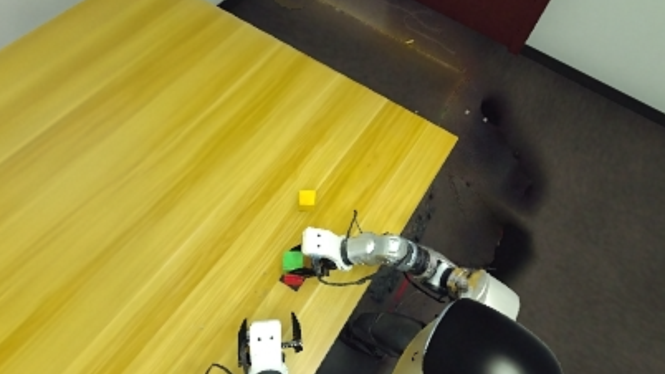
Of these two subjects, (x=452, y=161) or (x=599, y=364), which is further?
(x=452, y=161)

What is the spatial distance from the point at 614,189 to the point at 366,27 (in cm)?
165.7

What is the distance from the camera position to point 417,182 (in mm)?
1055

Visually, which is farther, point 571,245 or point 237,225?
point 571,245

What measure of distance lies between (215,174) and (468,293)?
674 mm

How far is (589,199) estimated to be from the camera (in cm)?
196.5

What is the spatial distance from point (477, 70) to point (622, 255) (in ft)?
4.092

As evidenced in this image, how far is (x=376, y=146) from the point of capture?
43.43 inches

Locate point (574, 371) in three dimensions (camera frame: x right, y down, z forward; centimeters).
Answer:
(96.4, 73.2, 157.5)

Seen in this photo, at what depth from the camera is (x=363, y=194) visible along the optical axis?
1029 mm

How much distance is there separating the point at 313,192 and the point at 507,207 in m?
1.293

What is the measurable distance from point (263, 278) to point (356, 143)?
1.417 feet

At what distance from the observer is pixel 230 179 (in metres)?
1.028

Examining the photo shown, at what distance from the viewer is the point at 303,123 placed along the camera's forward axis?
112.6cm

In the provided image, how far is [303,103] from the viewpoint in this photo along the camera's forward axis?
1.160 metres

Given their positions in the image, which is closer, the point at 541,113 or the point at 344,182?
the point at 344,182

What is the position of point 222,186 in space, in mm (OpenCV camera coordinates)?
(-268, -3, 1018)

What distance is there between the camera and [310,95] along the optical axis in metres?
1.176

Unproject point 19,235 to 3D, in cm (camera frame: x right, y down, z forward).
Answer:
(-67.6, 10.4, 93.2)

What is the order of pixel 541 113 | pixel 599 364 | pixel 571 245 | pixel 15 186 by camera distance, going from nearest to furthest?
pixel 15 186, pixel 599 364, pixel 571 245, pixel 541 113

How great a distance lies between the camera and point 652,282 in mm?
1772

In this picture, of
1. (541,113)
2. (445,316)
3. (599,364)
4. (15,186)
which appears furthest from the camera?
(541,113)

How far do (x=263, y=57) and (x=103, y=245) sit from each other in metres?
0.672
